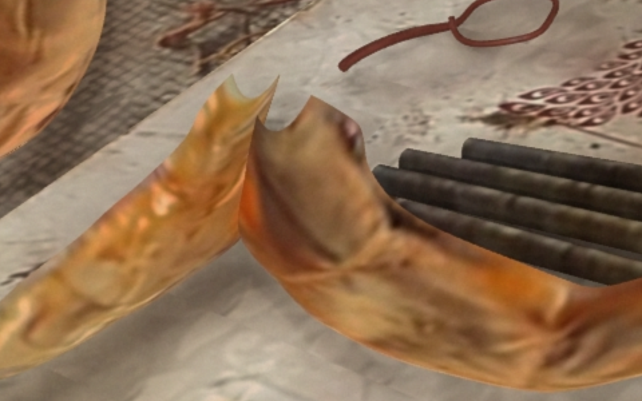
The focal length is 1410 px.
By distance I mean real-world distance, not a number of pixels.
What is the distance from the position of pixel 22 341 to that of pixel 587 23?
10.7 cm

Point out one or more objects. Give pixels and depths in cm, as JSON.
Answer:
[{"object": "long yellow-orange strip", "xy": [202, 187], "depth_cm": 21.2}, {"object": "curved orange strip", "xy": [318, 247], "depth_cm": 19.5}, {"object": "thin dark grey rods", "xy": [500, 205], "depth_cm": 19.3}]

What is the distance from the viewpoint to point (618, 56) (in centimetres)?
22.4

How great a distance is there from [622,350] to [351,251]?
0.142 ft

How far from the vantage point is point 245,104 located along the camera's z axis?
0.736 ft

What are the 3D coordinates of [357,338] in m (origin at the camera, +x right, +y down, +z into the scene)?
(0.005, 0.017, 0.174)

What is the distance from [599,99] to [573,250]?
42 mm

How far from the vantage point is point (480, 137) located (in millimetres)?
213

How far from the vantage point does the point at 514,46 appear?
0.23 m

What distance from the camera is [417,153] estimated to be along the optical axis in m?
0.20

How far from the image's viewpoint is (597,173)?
19.6cm

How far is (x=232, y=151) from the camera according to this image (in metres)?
0.22

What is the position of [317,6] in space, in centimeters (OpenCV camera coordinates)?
(-0.1, -3.5, 25.4)

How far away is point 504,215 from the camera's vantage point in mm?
193

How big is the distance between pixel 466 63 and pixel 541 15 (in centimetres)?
1.8
